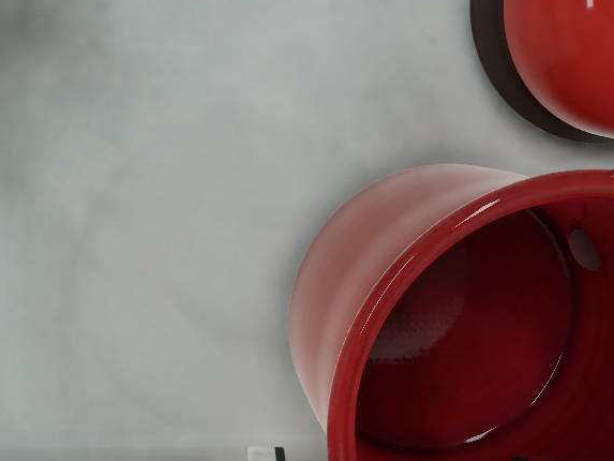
distance from camera to the point at <565, 354>? 26.1 cm or so.
What's the camera's distance to the point at <246, 409>? Roughly 25.0 cm from the viewpoint.
camera to the point at <72, 218> distance pls 23.3 cm, roughly.
What distance separates the point at <530, 316> from the camera? Somewhere near 25.7 cm.
Tell me if the point at <565, 348> is nearer to the camera than 49 cm. Return a boolean. true
Can you measure the point at <530, 316> to the point at <72, 218>? Just about 12.1 cm.
